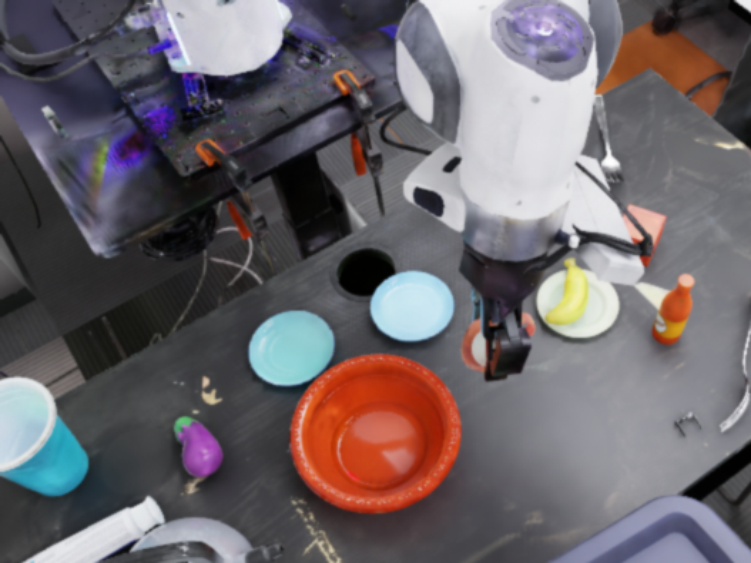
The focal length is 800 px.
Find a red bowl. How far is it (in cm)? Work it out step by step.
Position in the image: (406, 438)
Edge pixels: (289, 434), (461, 434)
Span in the image = 461 − 289 = 172 px
Physical span ≈ 17.7 cm
Distance from the camera = focal length × physical span ÷ span in the image = 800 × 17.7 ÷ 172 = 82.3 cm
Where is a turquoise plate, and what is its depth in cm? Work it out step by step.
Position in the image: (308, 337)
Edge pixels: (252, 368), (330, 328)
Span in the image = √((330 − 252)² + (368 − 328)²) = 88 px
Physical span ≈ 10.0 cm
Distance from the camera = focal length × physical span ÷ span in the image = 800 × 10.0 ÷ 88 = 90.9 cm
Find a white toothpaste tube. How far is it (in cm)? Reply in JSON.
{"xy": [114, 532], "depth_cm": 80.0}
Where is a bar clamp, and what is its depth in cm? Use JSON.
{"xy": [345, 79], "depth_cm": 110.5}
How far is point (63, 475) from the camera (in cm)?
82.5
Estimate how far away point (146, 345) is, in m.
1.825
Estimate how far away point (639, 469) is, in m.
0.851
